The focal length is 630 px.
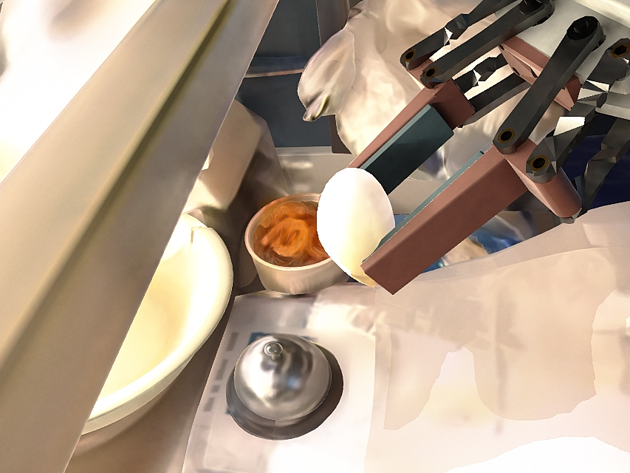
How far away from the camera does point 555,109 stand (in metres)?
0.476

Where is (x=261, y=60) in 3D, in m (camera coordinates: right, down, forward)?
(-0.046, -0.150, 0.544)

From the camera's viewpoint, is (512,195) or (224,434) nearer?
(512,195)

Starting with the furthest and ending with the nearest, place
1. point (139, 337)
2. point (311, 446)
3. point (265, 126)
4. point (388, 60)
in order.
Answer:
point (265, 126), point (139, 337), point (388, 60), point (311, 446)

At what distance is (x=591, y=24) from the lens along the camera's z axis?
0.690ft

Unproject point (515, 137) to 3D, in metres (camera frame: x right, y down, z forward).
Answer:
(0.067, -0.033, 0.209)

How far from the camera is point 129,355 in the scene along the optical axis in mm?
516

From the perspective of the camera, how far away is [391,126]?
25.9cm

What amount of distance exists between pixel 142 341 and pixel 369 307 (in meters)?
0.190

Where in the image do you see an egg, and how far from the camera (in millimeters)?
[362, 228], 231 millimeters

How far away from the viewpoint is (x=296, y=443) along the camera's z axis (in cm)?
41.9

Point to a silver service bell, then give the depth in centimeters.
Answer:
(272, 375), 42.2 centimeters

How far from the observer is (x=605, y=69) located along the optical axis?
20.0 cm

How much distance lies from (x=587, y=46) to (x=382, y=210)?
8.9 centimetres

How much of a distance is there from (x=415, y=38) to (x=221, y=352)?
0.939 feet

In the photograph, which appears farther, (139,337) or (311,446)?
(139,337)

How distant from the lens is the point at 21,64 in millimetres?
496

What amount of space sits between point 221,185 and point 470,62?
0.319 m

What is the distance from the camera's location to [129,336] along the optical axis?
533mm
